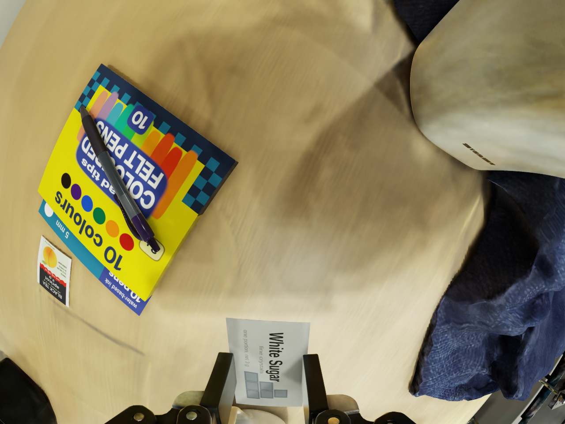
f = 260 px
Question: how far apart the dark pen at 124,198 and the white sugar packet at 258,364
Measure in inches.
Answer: 5.7 in.

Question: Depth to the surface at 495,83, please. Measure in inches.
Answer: 3.3 in.

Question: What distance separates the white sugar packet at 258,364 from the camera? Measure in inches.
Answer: 4.2 in.

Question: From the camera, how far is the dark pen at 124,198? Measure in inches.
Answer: 6.5 in.

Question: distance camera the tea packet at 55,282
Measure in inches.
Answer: 7.6 in.

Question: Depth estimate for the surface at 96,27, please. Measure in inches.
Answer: 6.6 in.

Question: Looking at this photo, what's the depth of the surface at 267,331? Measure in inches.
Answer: 4.2 in.

